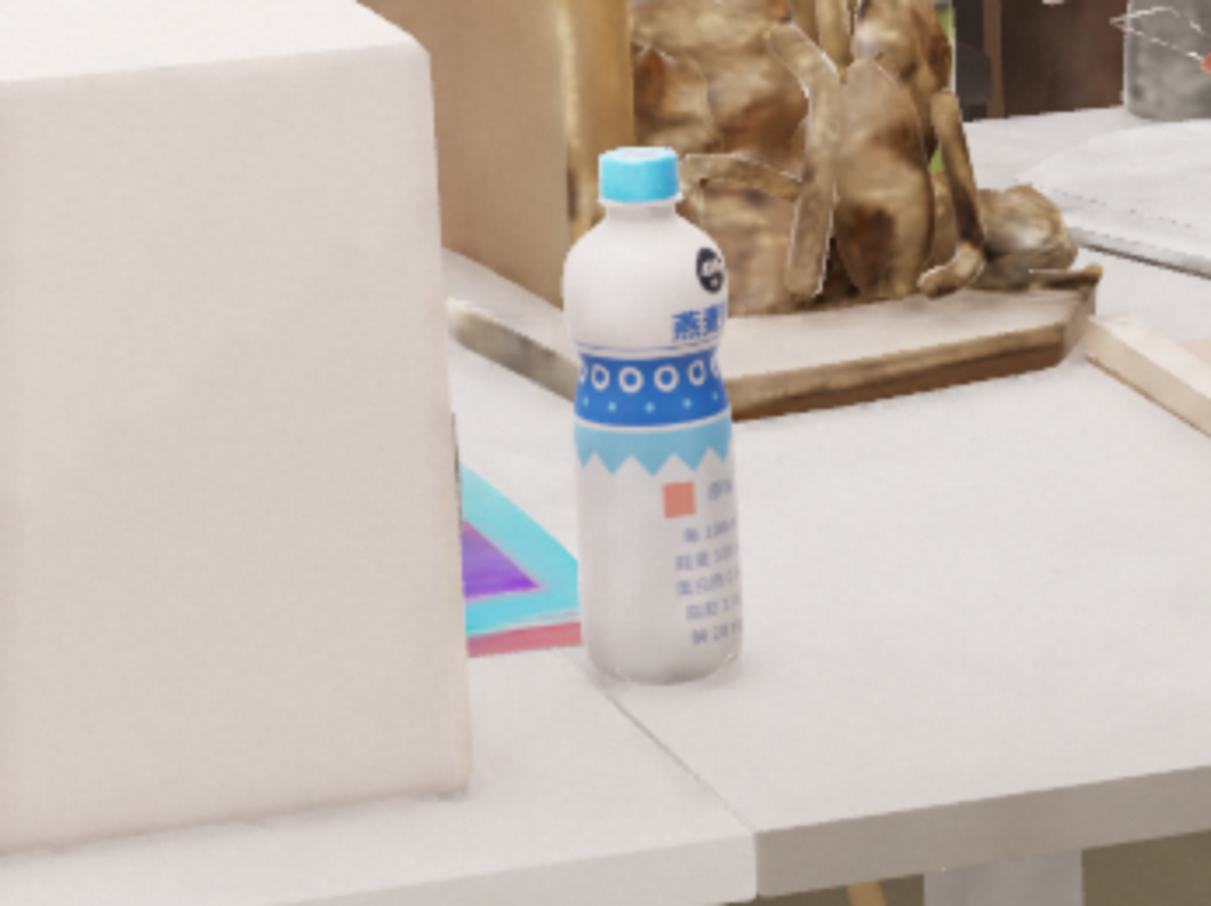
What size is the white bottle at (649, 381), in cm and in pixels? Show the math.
Actual span: about 18.6 cm
Edge pixels: (640, 203), (666, 685)
Span in pixels = sqrt((666 - 640)^2 + (685 - 203)^2) = 483 px
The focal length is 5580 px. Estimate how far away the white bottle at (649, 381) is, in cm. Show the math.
Distance = focal length * actual span / span in pixels = 5580 * 18.6 / 483 = 214.9 cm
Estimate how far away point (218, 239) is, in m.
1.944
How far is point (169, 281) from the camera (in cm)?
194.1
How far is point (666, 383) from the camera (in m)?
2.114
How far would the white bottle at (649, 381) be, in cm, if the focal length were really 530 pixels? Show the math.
Distance = focal length * actual span / span in pixels = 530 * 18.6 / 483 = 20.4 cm
